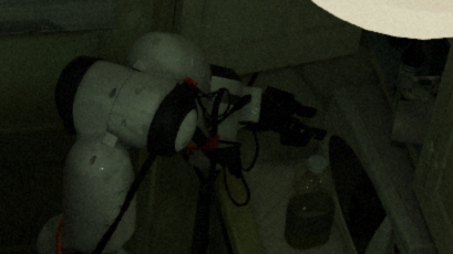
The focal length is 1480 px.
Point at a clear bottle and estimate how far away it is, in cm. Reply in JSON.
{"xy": [307, 234], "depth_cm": 301.8}
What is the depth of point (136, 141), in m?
2.196
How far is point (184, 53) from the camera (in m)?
2.270
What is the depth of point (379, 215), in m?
2.879
